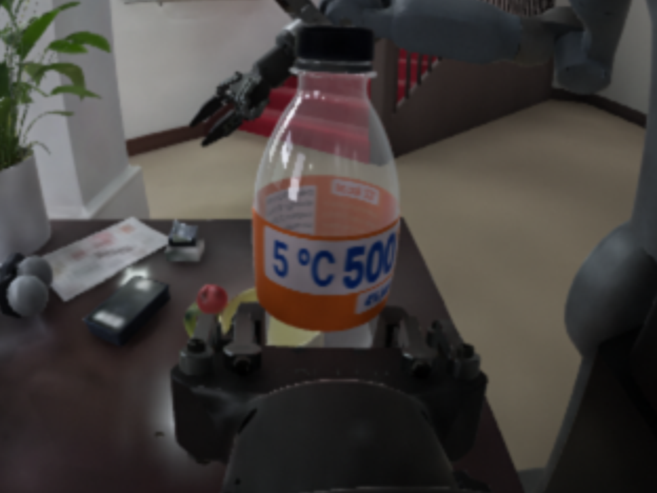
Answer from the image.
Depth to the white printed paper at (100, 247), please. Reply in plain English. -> In camera coordinates, the white printed paper at (100, 247) has a depth of 633 millimetres.
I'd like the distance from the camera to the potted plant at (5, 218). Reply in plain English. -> The potted plant at (5, 218) has a depth from the camera of 543 millimetres.
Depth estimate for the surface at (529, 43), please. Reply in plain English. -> The surface at (529, 43) sits 497 millimetres from the camera.
